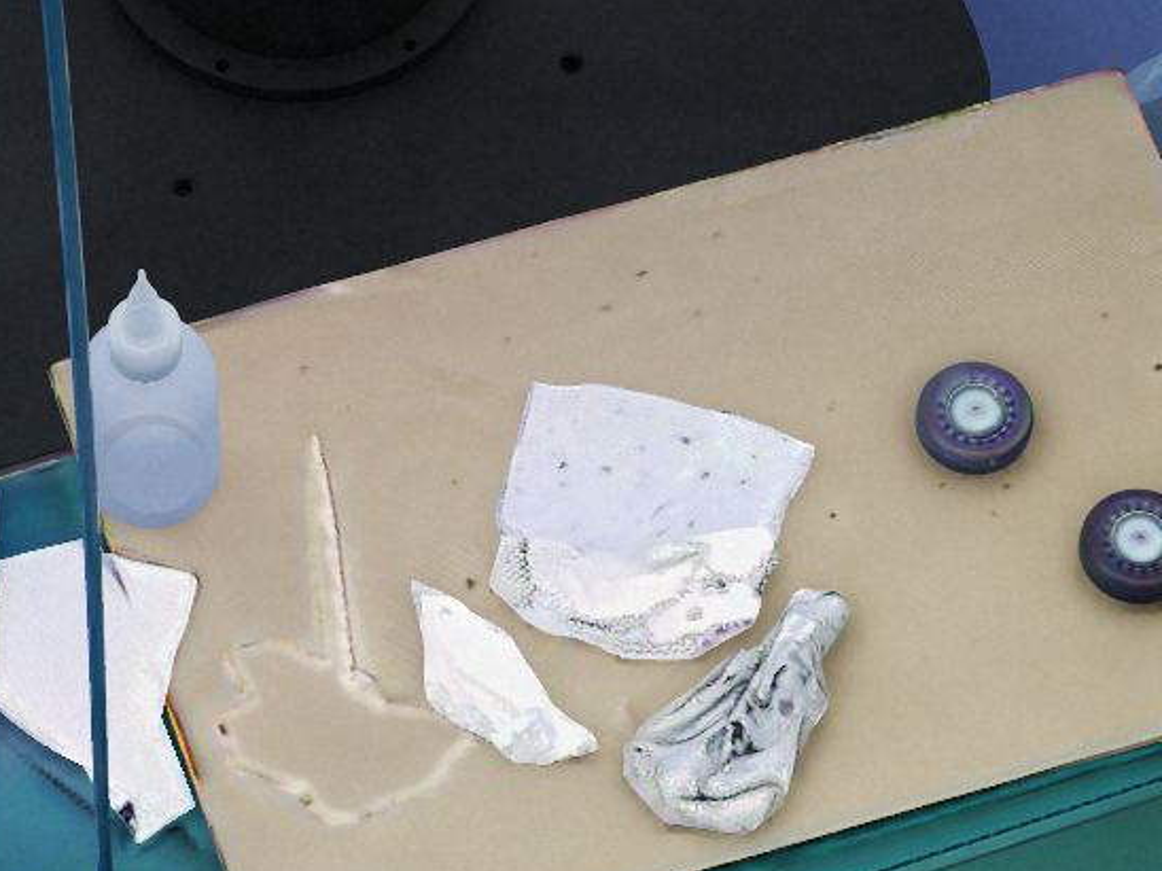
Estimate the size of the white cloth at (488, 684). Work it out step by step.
Actual span ~ 7.4 cm
Edge pixels: (424, 642), (593, 752)
Apparent span = sqrt((593 - 424)**2 + (752 - 642)**2) = 202 px
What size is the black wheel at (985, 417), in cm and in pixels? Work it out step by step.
Actual span ~ 4.4 cm
Edge pixels: (914, 417), (1034, 417)
Apparent span = 1034 - 914 = 120 px
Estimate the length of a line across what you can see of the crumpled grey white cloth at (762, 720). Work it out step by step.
Actual span ~ 4.6 cm
Edge pixels: (716, 667), (797, 761)
Apparent span = sqrt((797 - 716)**2 + (761 - 667)**2) = 124 px
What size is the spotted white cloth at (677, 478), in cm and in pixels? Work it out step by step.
Actual span ~ 10.4 cm
Edge pixels: (513, 455), (793, 495)
Apparent span = sqrt((793 - 513)**2 + (495 - 455)**2) = 283 px
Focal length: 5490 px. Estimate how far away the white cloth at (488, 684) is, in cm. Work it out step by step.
Distance = focal length * actual span / apparent span = 5490 * 7.4 / 202 = 201.1 cm
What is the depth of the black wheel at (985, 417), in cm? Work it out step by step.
Distance = focal length * actual span / apparent span = 5490 * 4.4 / 120 = 201.3 cm
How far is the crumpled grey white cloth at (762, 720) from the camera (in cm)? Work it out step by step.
Distance = focal length * actual span / apparent span = 5490 * 4.6 / 124 = 203.7 cm
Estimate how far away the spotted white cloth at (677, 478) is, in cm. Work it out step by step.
Distance = focal length * actual span / apparent span = 5490 * 10.4 / 283 = 201.8 cm
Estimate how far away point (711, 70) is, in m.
2.614
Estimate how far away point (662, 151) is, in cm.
259.6
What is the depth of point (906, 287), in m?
2.056
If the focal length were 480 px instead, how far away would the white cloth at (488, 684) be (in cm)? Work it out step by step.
Distance = focal length * actual span / apparent span = 480 * 7.4 / 202 = 17.6 cm
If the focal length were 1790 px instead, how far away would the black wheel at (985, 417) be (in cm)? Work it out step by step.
Distance = focal length * actual span / apparent span = 1790 * 4.4 / 120 = 65.6 cm
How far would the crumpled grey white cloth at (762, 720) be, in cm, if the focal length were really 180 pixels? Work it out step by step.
Distance = focal length * actual span / apparent span = 180 * 4.6 / 124 = 6.7 cm
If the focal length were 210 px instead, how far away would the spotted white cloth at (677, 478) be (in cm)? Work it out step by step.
Distance = focal length * actual span / apparent span = 210 * 10.4 / 283 = 7.7 cm
